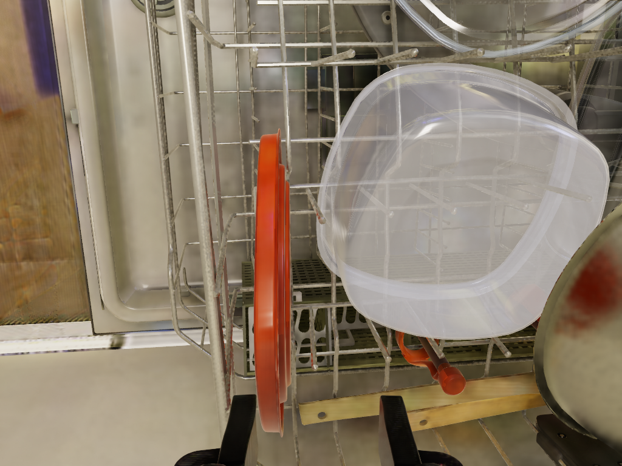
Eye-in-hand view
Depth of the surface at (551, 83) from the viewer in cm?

Around 74.0 cm

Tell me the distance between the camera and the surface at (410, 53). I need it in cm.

Around 27.3 cm

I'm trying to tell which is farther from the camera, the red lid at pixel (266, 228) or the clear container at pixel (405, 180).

The clear container

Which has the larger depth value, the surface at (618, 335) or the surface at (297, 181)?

The surface at (297, 181)

